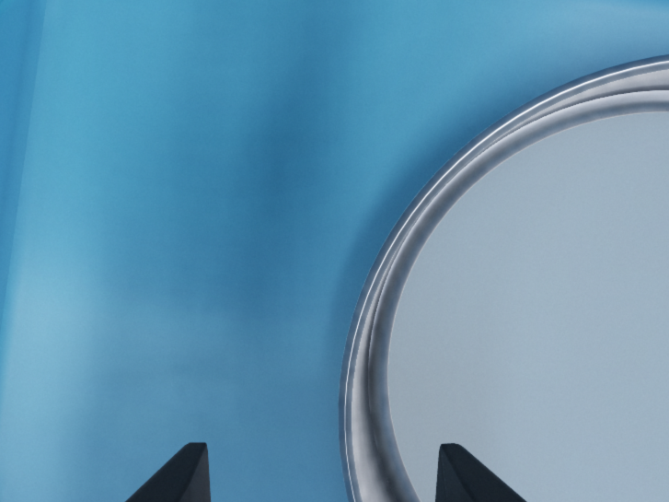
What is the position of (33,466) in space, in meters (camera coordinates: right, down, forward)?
(-0.081, 0.058, 0.220)

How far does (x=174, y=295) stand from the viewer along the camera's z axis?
8.33 inches

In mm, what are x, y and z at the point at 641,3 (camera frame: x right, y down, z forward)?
(73, -59, 192)

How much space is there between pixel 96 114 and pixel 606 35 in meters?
0.130

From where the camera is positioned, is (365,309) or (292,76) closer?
(365,309)

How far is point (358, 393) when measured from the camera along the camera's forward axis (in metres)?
0.187

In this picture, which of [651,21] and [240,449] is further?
[240,449]

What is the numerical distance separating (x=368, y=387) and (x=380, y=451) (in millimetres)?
16

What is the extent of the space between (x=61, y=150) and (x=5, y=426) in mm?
76

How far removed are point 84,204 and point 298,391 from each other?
7.4cm

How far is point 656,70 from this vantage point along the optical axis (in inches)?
6.20

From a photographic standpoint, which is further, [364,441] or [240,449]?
[240,449]

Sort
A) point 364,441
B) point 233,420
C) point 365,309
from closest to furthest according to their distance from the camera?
point 365,309
point 364,441
point 233,420

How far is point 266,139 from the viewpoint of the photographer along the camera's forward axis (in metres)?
0.206

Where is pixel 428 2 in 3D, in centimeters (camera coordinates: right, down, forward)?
(2.3, -6.1, 19.8)

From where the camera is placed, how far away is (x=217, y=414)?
213mm

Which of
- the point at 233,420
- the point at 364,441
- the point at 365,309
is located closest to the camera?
the point at 365,309

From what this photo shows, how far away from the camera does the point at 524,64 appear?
0.197 meters

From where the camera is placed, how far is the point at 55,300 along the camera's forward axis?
215 millimetres

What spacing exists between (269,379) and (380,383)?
2.9cm

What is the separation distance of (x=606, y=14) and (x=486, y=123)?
0.125 feet

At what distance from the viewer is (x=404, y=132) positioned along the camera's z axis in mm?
202

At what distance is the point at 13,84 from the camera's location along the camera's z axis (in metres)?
0.203
